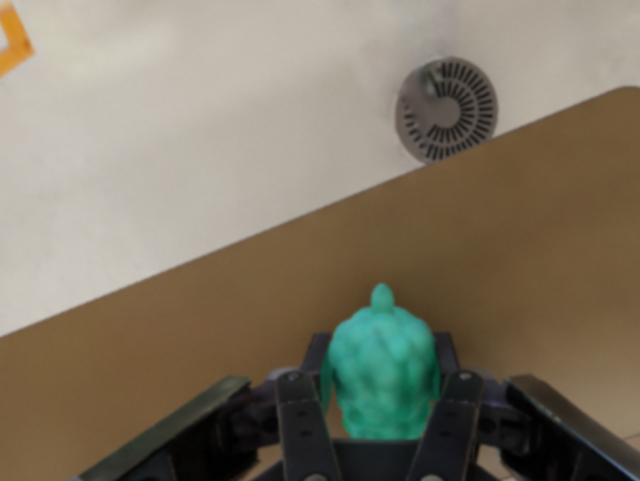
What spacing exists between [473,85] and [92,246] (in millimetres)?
910

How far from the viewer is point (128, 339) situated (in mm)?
251

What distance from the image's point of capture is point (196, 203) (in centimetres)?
114.7

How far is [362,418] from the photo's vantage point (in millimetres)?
176

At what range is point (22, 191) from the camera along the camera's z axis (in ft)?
4.072

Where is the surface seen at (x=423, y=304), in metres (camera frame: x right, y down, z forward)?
(0.048, 0.029, 0.218)

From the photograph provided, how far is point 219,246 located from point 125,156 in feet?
0.949

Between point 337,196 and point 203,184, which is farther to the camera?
point 203,184

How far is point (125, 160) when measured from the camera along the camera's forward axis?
118.7 centimetres

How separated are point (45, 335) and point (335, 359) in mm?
163

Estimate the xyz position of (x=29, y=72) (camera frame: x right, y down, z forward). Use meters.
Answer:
(-0.630, -0.363, 1.243)

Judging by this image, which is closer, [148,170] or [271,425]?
[271,425]

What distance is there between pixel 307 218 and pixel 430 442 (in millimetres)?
138

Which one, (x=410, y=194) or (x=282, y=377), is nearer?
(x=282, y=377)

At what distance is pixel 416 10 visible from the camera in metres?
1.050

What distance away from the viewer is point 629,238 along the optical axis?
199 millimetres

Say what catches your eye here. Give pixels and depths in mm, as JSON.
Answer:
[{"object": "teal toy grapes", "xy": [377, 367], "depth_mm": 166}]

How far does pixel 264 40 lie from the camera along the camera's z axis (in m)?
1.122
